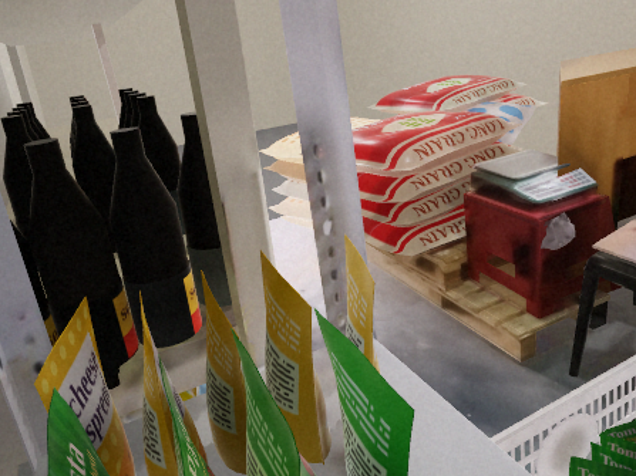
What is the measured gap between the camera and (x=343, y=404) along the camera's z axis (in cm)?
33.7

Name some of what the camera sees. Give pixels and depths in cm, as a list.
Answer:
- yellow pouch (286,321): 38.3 cm
- red stool (541,233): 196.1 cm
- white plastic basket (561,436): 87.0 cm

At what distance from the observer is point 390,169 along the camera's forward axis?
82.58 inches

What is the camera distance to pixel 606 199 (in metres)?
2.07

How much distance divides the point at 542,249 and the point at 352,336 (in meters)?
1.79

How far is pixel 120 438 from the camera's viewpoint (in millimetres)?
380

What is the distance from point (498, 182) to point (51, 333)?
6.444ft

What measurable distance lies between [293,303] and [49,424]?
16.6cm

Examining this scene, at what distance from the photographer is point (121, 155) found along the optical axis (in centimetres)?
51.5

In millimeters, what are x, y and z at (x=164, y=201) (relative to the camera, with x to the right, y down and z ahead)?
(-164, -40, 536)

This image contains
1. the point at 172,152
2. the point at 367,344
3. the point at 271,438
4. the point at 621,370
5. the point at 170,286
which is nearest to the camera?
the point at 271,438

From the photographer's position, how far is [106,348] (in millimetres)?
533

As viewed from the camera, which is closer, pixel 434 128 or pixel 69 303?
pixel 69 303

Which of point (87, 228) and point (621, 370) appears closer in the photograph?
point (87, 228)

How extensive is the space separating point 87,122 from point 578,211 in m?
1.86

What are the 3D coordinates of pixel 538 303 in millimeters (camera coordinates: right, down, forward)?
(900, 264, 2099)

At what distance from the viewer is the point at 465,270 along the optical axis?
253.9cm

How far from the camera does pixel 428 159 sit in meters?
2.13
